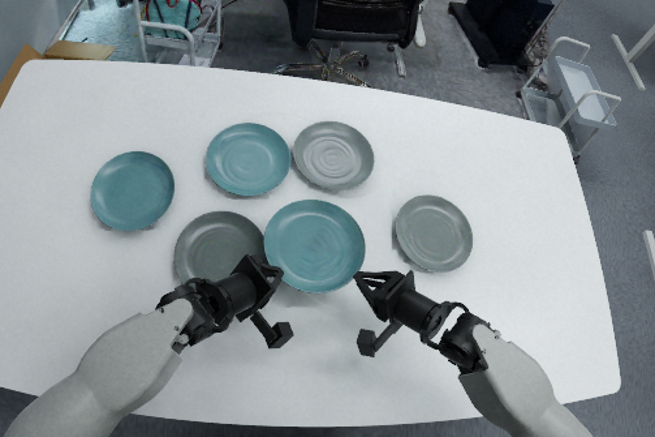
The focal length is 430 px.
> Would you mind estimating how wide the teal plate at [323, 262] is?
The teal plate at [323, 262] has a width of 184 mm.
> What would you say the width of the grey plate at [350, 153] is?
Edge to edge, the grey plate at [350, 153] spans about 183 mm.
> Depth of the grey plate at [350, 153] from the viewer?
Measured from the camera, the grey plate at [350, 153] is 961 mm away.
